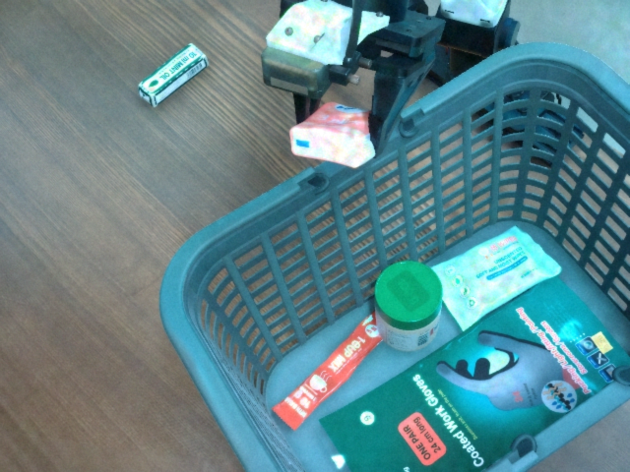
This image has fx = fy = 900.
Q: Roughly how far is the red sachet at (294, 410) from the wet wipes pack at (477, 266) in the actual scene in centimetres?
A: 24.4 centimeters
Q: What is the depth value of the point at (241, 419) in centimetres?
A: 66.0 centimeters
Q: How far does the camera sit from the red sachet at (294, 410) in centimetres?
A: 90.9 centimeters
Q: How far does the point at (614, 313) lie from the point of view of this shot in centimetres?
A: 92.7 centimeters
